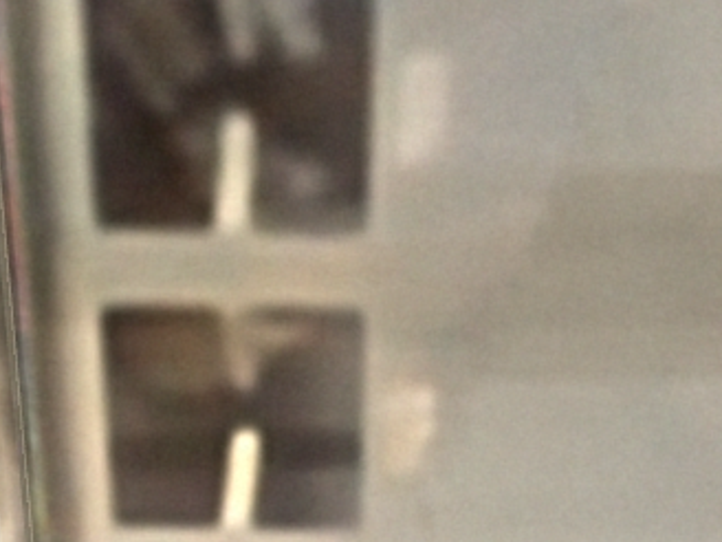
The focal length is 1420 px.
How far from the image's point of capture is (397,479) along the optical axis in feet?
0.285

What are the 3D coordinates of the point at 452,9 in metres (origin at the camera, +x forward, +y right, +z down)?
(0.076, 0.005, -0.014)

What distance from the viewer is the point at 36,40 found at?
78mm

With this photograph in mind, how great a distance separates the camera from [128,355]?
0.085m

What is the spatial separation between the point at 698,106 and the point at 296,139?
0.022m

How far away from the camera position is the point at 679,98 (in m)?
0.077

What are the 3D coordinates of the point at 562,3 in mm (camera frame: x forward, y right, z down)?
(75, 11, -14)

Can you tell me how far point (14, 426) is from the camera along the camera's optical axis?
85 mm

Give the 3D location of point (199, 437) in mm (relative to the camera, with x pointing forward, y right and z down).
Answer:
(87, -10, 10)

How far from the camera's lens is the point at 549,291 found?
0.268 feet

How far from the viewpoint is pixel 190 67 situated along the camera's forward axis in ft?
0.256

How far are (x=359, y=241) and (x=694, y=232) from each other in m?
0.019

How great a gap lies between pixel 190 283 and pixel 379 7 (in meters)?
0.020

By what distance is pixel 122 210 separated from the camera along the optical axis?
0.267ft

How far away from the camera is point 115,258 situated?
0.083 meters

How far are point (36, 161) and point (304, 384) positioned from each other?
0.020 m
